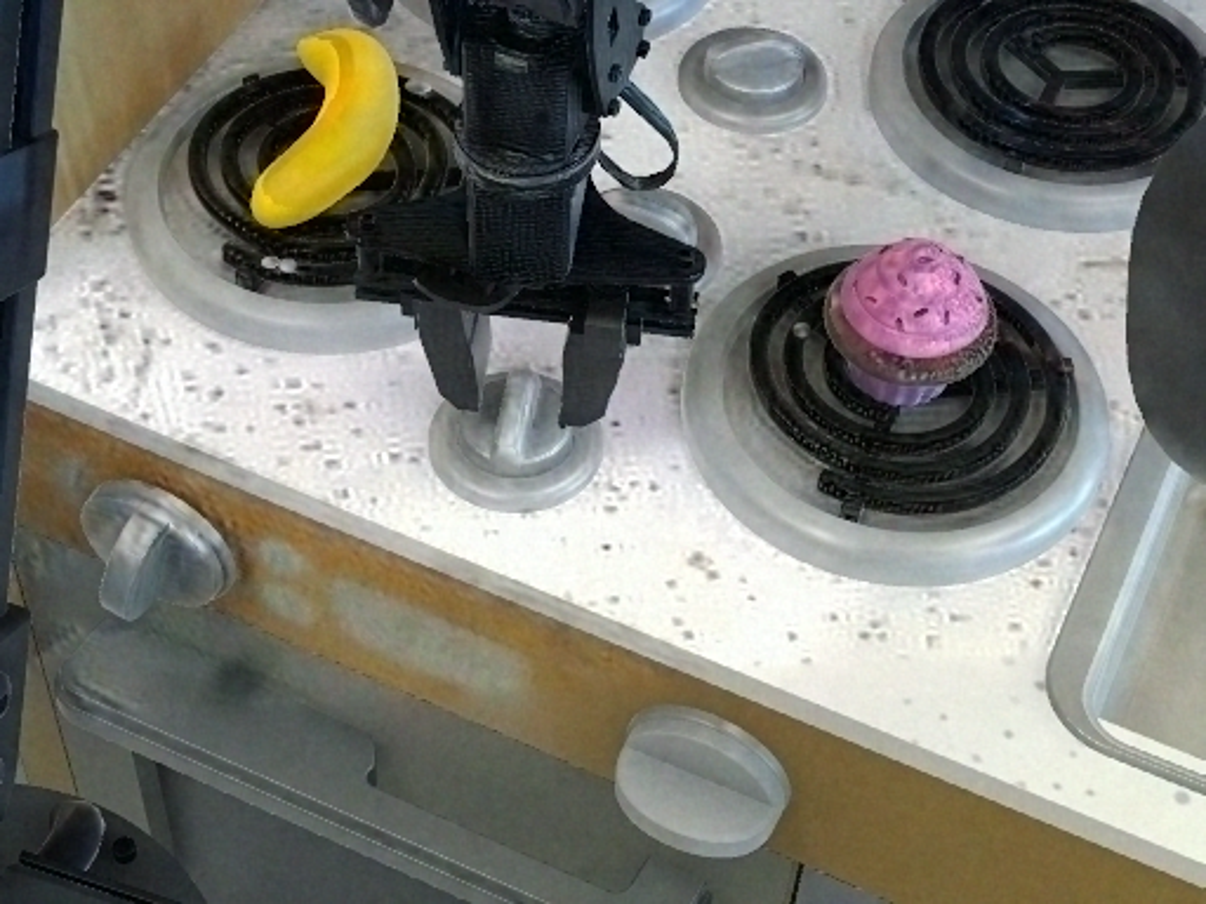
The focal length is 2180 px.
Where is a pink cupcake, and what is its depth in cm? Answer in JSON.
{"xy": [931, 342], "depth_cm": 64.0}
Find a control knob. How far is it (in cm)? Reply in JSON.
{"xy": [674, 778], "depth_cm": 66.7}
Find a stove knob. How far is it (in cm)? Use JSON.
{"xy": [778, 76], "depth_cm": 77.7}
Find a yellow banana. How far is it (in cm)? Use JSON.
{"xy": [359, 69], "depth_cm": 71.8}
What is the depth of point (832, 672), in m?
0.631
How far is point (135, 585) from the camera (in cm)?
70.3
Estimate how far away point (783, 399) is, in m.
0.671
